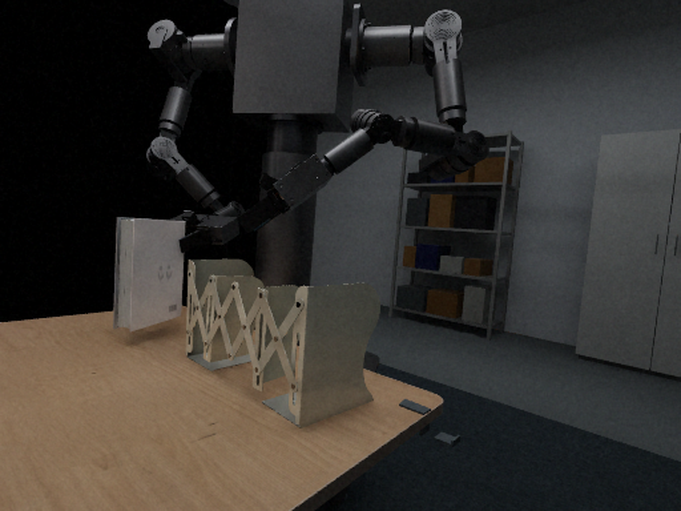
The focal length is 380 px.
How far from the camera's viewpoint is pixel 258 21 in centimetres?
97.8

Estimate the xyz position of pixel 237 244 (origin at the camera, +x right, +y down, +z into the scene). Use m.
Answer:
(-0.633, -0.069, 2.345)

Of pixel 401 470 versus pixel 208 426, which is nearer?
pixel 208 426

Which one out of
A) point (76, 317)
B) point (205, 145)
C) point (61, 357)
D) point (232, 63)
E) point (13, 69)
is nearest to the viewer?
point (61, 357)

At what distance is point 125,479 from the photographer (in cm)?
34.8

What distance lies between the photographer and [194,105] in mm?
2046

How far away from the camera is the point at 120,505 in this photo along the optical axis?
317 mm

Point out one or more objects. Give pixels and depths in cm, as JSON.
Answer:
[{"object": "expandable metal book stand", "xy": [278, 321], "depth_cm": 54.2}, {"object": "white hardcover book", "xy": [154, 284], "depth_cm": 75.5}]

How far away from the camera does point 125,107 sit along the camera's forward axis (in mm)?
1801

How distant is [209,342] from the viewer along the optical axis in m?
0.596

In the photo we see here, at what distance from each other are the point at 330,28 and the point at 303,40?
72 mm

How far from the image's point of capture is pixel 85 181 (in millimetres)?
1683

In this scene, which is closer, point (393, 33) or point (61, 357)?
point (61, 357)

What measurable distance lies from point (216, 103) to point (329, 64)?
139.1 centimetres

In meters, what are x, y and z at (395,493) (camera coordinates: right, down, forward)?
(0.180, 0.773, 1.242)

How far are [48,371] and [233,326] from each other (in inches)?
10.63

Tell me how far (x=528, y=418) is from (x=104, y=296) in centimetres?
211.6

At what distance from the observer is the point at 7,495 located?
0.317 metres
